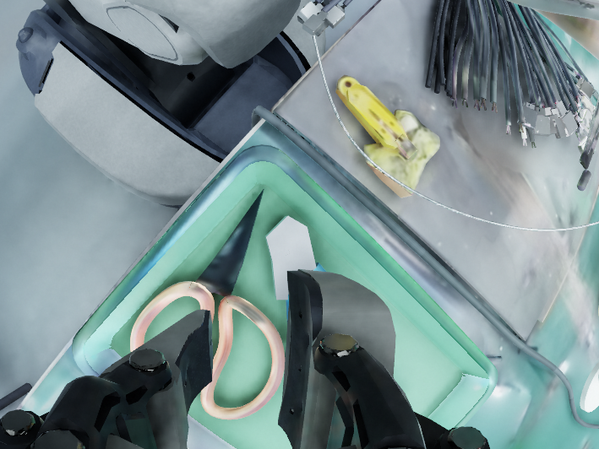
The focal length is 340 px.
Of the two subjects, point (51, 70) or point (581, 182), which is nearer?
point (581, 182)

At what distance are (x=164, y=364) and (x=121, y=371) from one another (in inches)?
0.41

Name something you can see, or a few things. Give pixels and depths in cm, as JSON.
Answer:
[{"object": "white stand", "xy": [592, 381], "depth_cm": 23.1}, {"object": "orange handled scissors", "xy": [225, 273], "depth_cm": 17.4}, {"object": "yellow cutter", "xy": [379, 124], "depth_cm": 17.7}]

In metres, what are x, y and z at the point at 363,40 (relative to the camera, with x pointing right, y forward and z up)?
(0.043, 0.190, 0.115)

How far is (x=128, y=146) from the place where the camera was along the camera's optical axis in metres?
0.549

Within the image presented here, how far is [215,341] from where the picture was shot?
180 mm

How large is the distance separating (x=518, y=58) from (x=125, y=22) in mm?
420

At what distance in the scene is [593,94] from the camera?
218 mm

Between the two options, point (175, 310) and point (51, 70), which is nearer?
point (175, 310)

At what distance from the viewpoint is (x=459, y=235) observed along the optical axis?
0.200 metres

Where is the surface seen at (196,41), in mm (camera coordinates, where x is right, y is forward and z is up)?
(-101, 294, 184)

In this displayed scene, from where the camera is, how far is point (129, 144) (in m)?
0.548

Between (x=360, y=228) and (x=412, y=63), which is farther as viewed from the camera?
(x=412, y=63)

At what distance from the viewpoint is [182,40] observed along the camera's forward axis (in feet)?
0.945

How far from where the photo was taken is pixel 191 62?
0.333 m

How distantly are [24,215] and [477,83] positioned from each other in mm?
1168

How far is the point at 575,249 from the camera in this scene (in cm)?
22.3

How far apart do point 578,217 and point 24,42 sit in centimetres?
94.3
